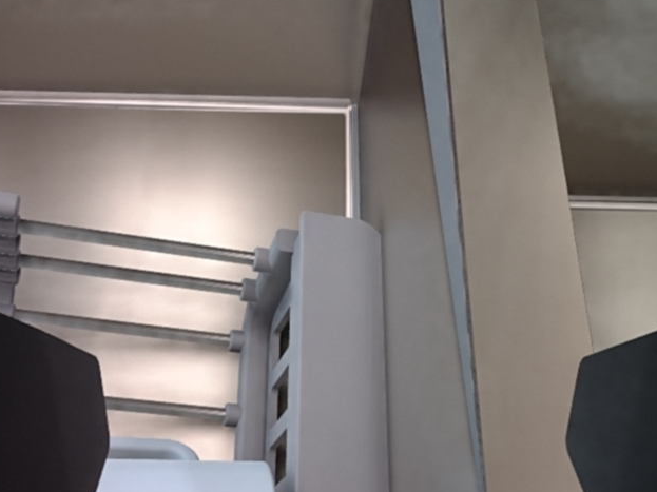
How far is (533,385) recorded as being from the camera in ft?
0.540

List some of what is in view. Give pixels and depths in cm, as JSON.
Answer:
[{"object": "grey dish rack", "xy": [317, 479], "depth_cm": 28.1}]

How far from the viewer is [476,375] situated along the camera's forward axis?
16.6 cm

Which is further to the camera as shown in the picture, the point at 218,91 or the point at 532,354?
the point at 218,91

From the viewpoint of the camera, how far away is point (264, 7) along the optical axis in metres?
0.394

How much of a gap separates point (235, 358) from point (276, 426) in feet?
0.166

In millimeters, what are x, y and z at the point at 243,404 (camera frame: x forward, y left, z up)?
(359, 37, -68)

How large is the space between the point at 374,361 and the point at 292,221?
125 millimetres

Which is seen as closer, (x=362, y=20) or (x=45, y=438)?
(x=45, y=438)

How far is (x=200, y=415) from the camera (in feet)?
1.163

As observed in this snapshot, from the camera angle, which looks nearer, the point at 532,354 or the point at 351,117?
the point at 532,354

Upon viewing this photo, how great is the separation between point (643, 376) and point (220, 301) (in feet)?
1.088

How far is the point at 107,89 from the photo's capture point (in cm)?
44.3

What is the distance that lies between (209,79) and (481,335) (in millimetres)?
302

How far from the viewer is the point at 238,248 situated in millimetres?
406

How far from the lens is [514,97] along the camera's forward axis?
20.0 centimetres

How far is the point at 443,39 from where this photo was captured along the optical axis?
0.211 meters

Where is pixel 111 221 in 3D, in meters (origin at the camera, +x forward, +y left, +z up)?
(0.410, 0.107, 0.012)
